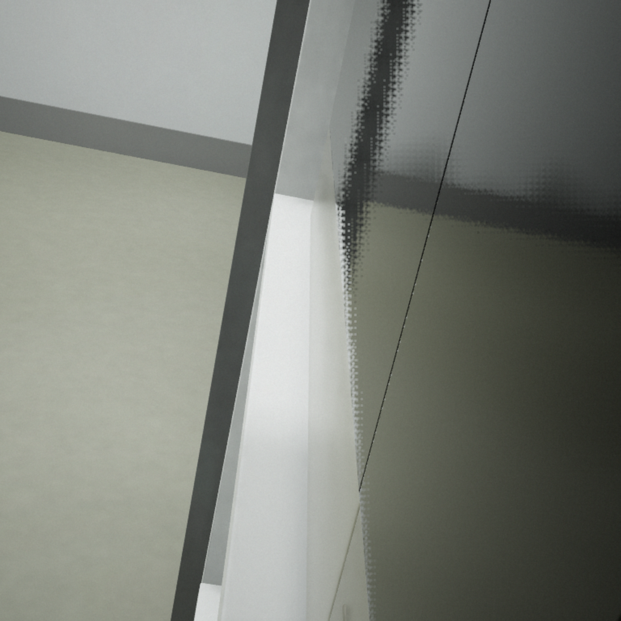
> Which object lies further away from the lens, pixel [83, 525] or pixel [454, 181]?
Pixel [83, 525].
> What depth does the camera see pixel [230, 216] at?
216.1 centimeters.
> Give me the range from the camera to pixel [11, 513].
100.5 centimeters.
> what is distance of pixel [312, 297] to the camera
42.0 centimeters.
